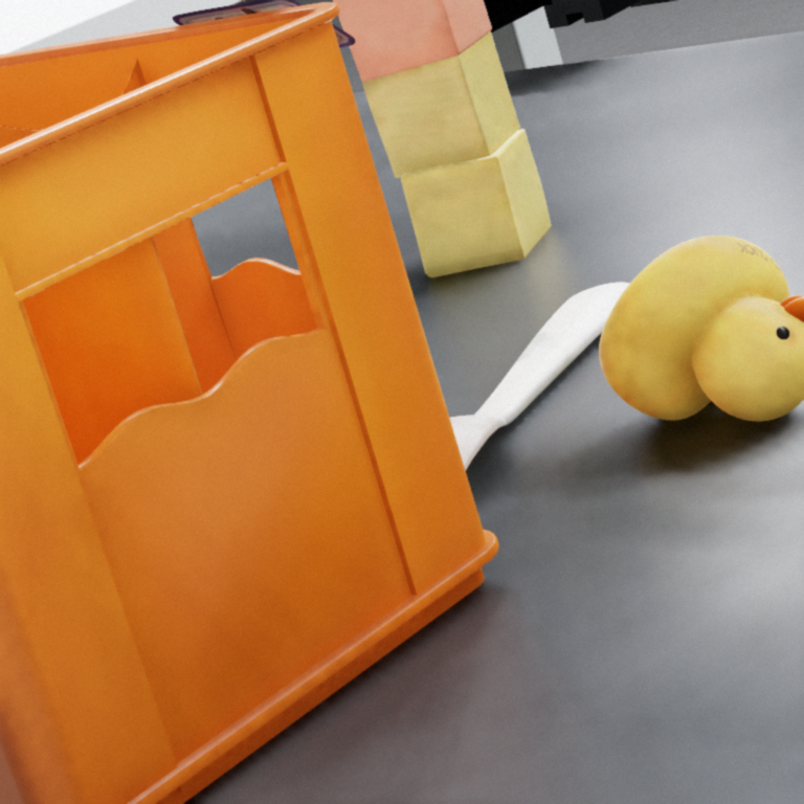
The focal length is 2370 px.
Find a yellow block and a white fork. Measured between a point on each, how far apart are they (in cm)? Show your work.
Yellow block: at (506, 213), depth ≈ 75.5 cm
White fork: at (538, 360), depth ≈ 63.3 cm
Offset in the image plane ≈ 4.9 cm
Depth offset = 75.5 - 63.3 = 12.2 cm
Straight-line distance = √(offset in the image plane² + depth offset²) = √(4.9² + 12.2²) = 13.1 cm
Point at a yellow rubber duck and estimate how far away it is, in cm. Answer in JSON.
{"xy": [657, 351], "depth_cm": 55.4}
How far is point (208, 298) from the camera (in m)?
0.534
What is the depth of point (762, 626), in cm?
45.1
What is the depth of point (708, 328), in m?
0.548
